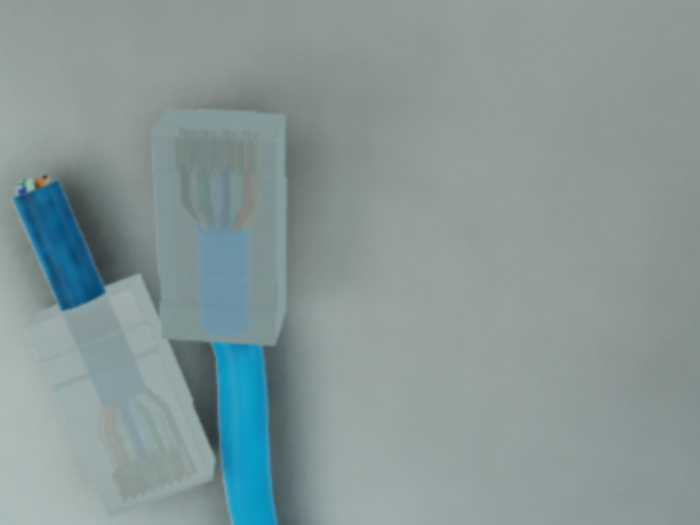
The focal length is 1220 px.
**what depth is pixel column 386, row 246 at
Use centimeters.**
13.0 centimeters

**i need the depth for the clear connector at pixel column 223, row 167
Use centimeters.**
11.4 centimeters

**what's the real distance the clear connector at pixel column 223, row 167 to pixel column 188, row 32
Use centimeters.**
1.9 centimeters

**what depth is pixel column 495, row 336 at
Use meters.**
0.132 meters

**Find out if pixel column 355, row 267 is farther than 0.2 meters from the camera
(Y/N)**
N

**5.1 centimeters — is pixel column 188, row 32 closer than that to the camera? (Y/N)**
N

